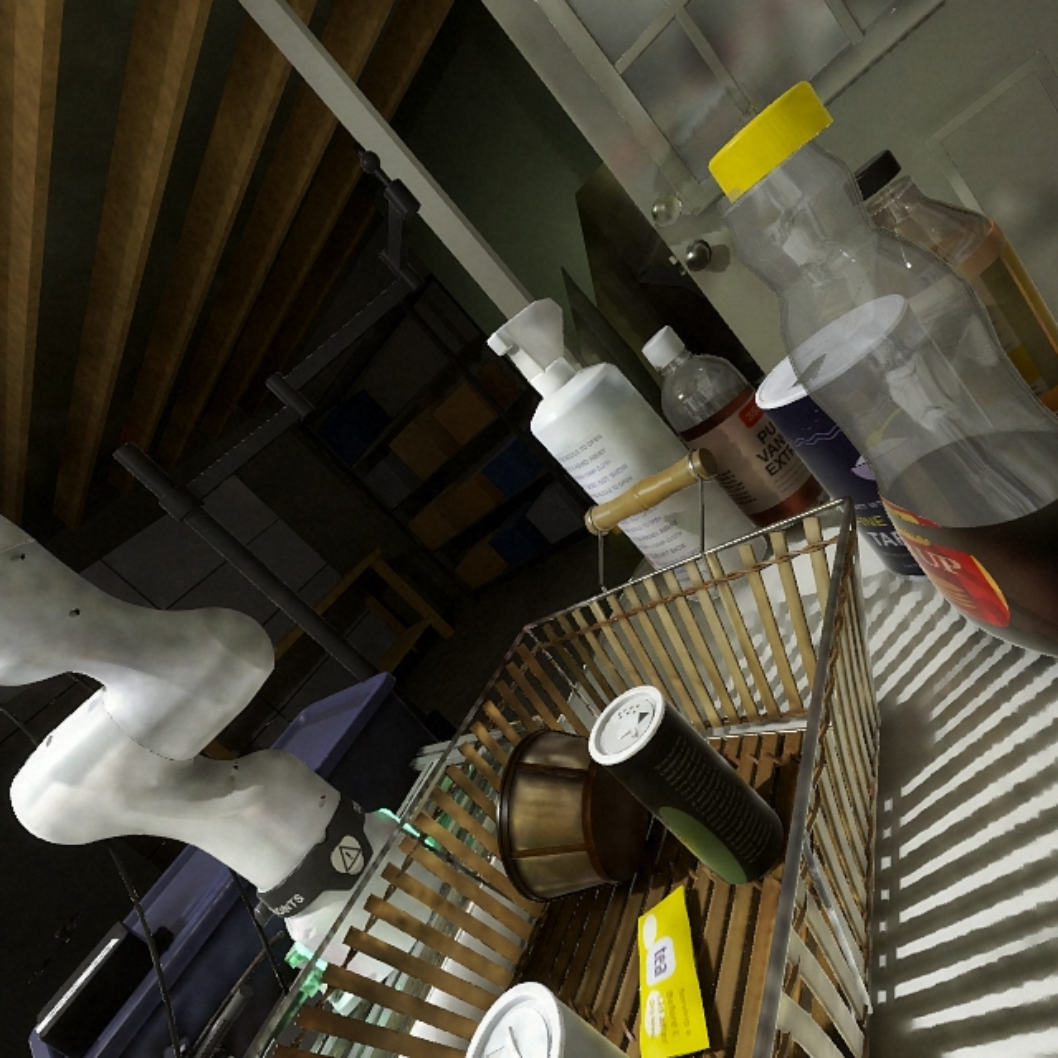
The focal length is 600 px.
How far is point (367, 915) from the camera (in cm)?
59.5
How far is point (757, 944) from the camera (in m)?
0.245
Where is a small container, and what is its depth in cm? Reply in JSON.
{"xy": [620, 734], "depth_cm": 26.3}
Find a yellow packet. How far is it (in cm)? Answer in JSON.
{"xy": [676, 981], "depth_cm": 24.9}
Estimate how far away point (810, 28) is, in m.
1.096
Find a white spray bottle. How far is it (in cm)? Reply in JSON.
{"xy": [584, 419], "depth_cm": 43.8}
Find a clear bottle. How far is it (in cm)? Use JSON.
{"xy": [1009, 511], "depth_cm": 21.5}
